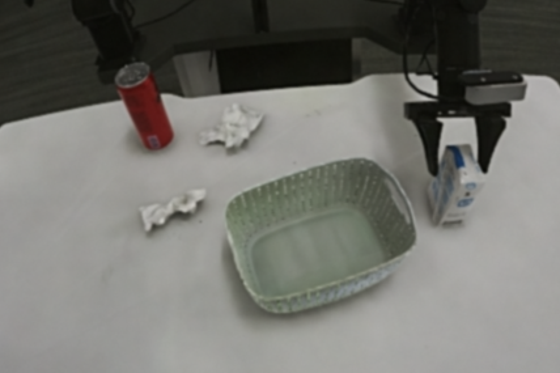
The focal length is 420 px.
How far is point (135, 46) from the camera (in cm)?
79.1
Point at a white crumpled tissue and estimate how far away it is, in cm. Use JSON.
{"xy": [224, 131], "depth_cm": 65.7}
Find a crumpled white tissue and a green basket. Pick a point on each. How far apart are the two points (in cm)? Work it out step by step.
Crumpled white tissue: at (234, 113), depth ≈ 68.4 cm
Green basket: at (278, 258), depth ≈ 55.7 cm
Gap in the image plane ≈ 23.8 cm
Depth gap = 68.4 − 55.7 = 12.7 cm
Straight-line distance = √(gap in the image plane² + depth gap²) = √(23.8² + 12.7²) = 27.0 cm
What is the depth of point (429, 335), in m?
0.485
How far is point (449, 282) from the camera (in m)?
0.517
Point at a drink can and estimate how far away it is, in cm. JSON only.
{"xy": [140, 92], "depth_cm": 56.8}
